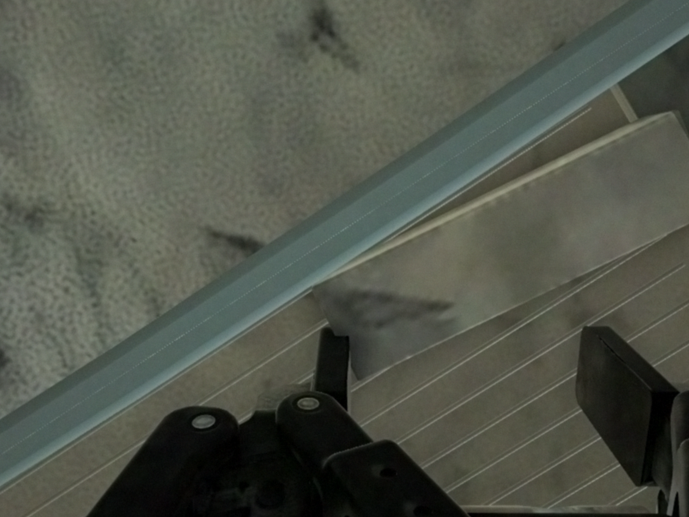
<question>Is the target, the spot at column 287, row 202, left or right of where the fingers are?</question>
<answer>left</answer>
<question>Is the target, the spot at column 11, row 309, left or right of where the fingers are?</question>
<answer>left</answer>
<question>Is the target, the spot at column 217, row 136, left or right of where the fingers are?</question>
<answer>left</answer>
